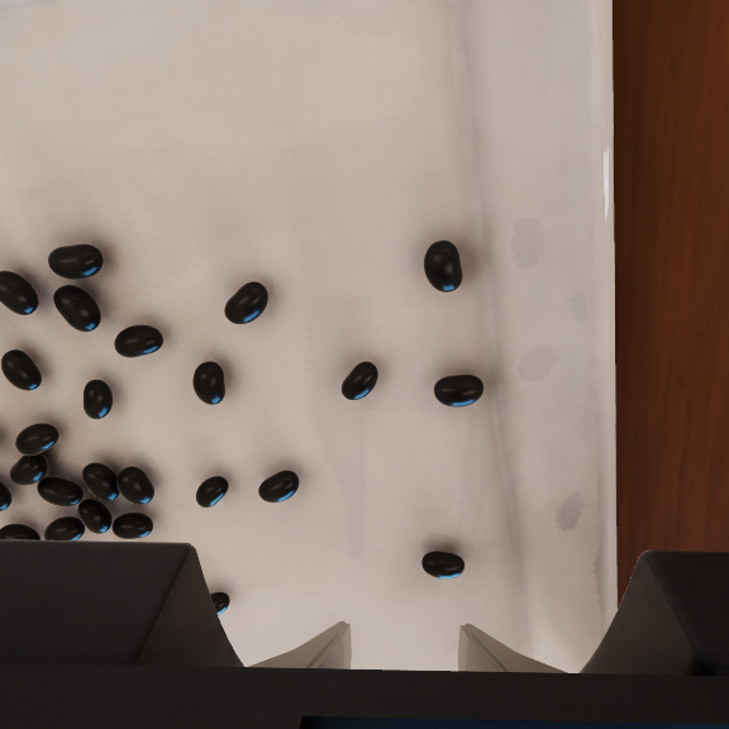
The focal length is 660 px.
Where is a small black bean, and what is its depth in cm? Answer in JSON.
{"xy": [362, 375], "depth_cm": 13.2}
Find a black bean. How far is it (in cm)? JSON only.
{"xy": [439, 567], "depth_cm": 15.6}
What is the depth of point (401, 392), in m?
0.14
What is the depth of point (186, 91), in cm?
11.2
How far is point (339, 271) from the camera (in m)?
0.13
